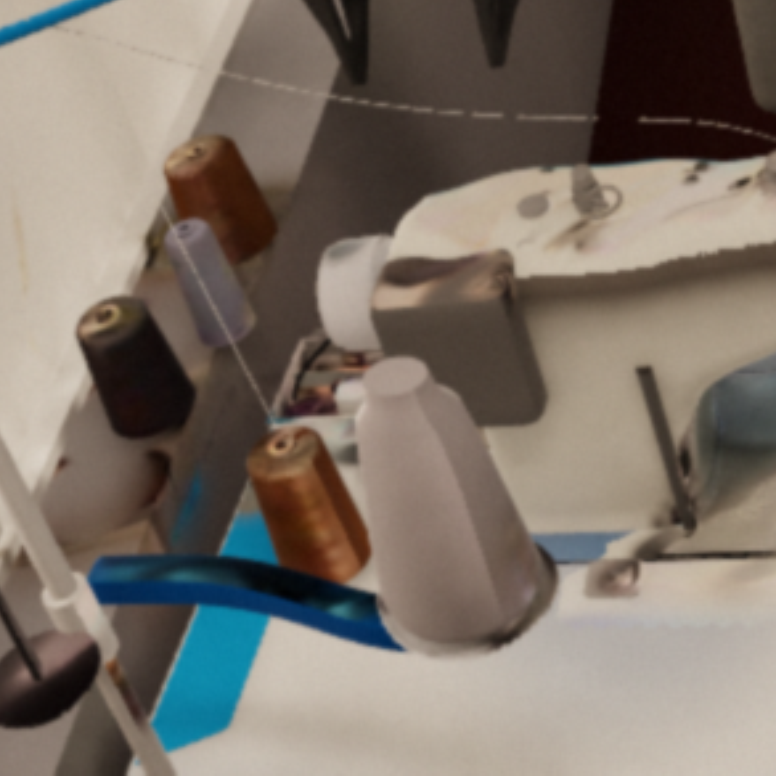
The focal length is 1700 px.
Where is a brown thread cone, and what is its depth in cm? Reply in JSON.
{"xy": [199, 168], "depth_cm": 151.5}
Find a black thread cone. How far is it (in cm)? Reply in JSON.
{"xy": [136, 374], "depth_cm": 135.3}
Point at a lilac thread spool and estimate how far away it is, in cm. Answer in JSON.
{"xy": [210, 274], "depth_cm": 142.0}
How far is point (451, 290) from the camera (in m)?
1.059
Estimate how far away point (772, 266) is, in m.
1.018
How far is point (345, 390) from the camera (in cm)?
134.1
